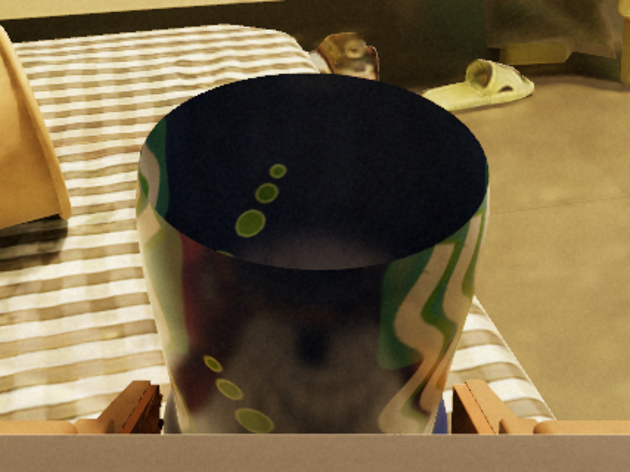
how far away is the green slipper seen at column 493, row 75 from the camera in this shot It's about 164.8 centimetres away.
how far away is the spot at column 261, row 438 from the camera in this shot It's about 11.4 centimetres away.
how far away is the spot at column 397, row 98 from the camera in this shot It's about 18.1 centimetres away.
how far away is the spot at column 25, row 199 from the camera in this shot It's about 35.4 centimetres away.
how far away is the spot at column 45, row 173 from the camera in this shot It's about 34.8 centimetres away.
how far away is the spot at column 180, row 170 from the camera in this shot It's about 18.2 centimetres away.
